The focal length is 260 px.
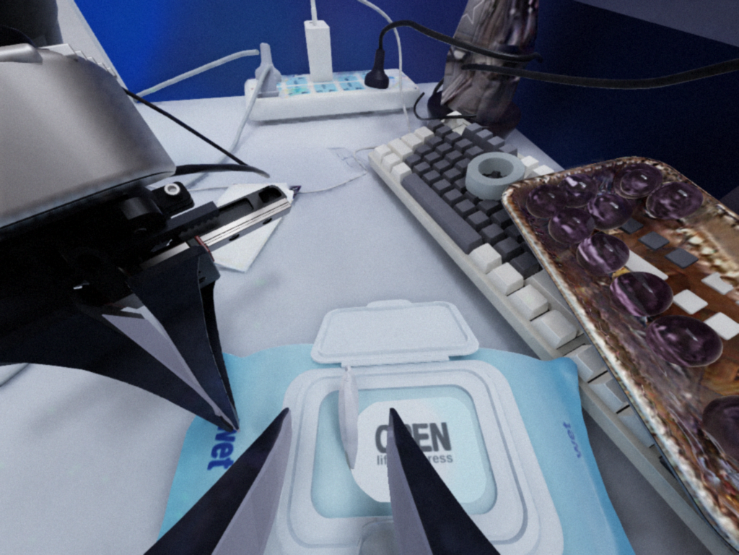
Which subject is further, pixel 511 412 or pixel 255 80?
pixel 255 80

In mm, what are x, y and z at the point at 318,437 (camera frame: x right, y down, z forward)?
(-24, 76, 124)

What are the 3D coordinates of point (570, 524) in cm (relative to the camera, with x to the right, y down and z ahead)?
(7.8, 9.5, 10.1)

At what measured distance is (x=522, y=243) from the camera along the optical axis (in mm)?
218

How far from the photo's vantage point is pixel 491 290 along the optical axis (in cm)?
20.8

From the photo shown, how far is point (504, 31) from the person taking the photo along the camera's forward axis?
0.930 feet

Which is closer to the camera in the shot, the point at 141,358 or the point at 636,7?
the point at 141,358

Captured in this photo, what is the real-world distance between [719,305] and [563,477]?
162 millimetres

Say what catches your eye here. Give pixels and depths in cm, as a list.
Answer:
- white wet wipe (345, 420): 10.6 cm
- white power strip (356, 100): 41.6 cm
- grey cable (255, 93): 35.9 cm
- gold tray (657, 383): 13.1 cm

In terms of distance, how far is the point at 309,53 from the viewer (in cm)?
39.9

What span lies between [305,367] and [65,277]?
0.350ft

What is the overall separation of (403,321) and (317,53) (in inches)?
17.44

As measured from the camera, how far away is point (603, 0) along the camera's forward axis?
6.34 inches

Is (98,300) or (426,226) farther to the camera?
(426,226)

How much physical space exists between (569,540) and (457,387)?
6.3cm

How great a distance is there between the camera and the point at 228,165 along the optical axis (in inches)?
3.80

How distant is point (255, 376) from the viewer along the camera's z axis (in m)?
0.156

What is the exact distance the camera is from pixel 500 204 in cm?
25.0
